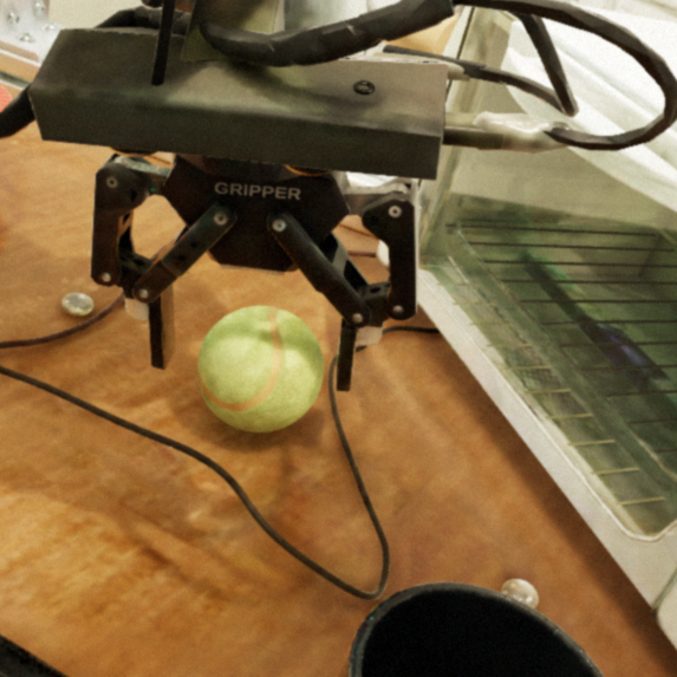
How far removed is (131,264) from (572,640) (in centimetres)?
26.1

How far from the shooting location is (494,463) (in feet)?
1.679

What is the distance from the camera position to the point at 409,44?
2.020ft

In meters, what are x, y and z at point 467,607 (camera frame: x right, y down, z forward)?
(0.041, 0.086, 0.295)

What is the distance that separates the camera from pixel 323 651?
376 mm

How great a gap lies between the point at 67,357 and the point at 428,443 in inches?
7.83

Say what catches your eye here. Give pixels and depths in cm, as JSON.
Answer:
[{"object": "yellow tennis ball", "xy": [279, 377], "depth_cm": 44.0}, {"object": "cord", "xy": [352, 591], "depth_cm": 39.0}]

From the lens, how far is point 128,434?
1.477 feet

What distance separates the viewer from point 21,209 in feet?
1.951

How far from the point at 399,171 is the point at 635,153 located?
5.09 inches

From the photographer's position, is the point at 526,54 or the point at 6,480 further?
the point at 526,54

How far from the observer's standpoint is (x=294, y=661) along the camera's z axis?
36.9 cm

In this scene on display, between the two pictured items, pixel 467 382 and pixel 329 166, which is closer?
pixel 329 166

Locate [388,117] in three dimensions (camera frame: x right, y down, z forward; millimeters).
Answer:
(15, -69, 294)

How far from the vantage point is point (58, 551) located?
0.381m

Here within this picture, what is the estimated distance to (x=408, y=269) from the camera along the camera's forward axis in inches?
16.21

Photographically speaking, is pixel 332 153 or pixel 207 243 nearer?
pixel 332 153

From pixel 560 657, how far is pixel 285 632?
0.131 m
